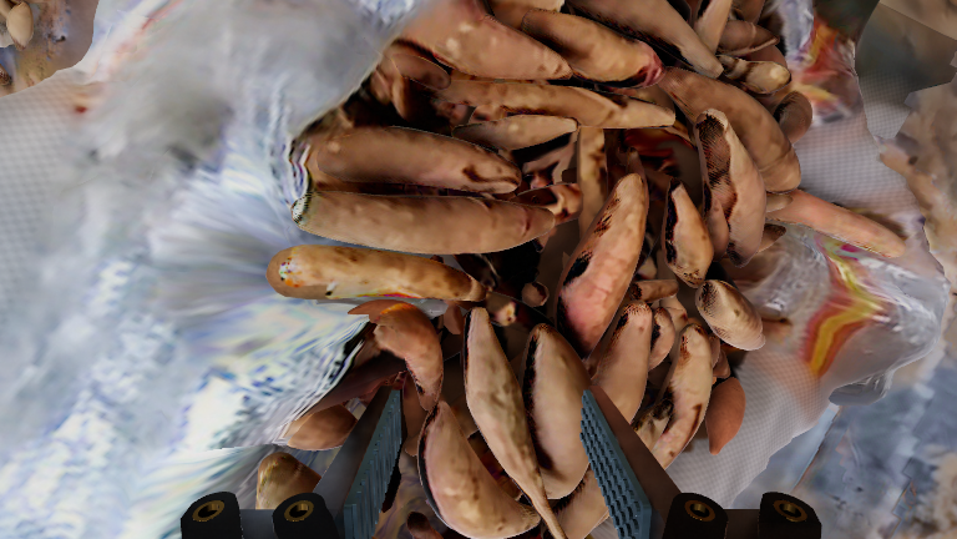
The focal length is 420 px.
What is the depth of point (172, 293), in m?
0.145
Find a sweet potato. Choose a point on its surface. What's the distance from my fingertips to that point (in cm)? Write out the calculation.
Where the fingertips would meet: pixel (490, 406), depth: about 16.9 cm
Sweet potato: pixel (500, 404), depth: about 18.4 cm
Forward = object depth - fingertip depth = 18.4 - 16.9 = 1.5 cm
Right of the fingertips: about 0.5 cm
Down from the fingertips: about 0.4 cm
Straight-line distance = sqrt(forward^2 + right^2 + down^2) = sqrt(1.5^2 + 0.5^2 + 0.4^2) = 1.6 cm
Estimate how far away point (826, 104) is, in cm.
27.7
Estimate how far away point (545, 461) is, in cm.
19.9
